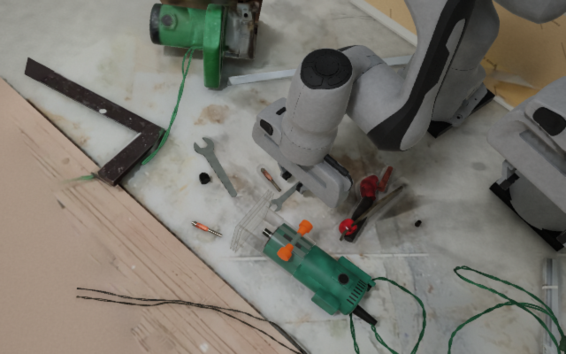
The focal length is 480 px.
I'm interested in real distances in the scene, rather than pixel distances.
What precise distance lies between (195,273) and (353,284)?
0.834 ft

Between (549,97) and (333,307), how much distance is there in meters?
0.436

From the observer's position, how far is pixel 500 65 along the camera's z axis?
1.187 m

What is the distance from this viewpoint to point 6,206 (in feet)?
2.626

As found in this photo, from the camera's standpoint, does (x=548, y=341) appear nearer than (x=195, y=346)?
No

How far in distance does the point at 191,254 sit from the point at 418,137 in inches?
16.08

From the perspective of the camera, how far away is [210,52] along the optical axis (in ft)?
2.975

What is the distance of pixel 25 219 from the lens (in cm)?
79.2

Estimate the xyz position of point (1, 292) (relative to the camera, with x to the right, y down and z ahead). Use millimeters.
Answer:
(-425, 174, 726)

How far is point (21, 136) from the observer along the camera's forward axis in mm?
877

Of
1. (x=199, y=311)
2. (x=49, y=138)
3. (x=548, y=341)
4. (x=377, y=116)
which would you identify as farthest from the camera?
(x=49, y=138)

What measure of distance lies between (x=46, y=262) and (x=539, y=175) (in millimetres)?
708

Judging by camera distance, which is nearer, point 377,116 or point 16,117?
point 377,116

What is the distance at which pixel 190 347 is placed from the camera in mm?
721

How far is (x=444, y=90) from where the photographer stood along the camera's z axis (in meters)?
0.976

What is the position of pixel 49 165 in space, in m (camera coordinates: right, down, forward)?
(-0.415, -0.021, 0.853)

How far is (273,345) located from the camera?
73.9 centimetres
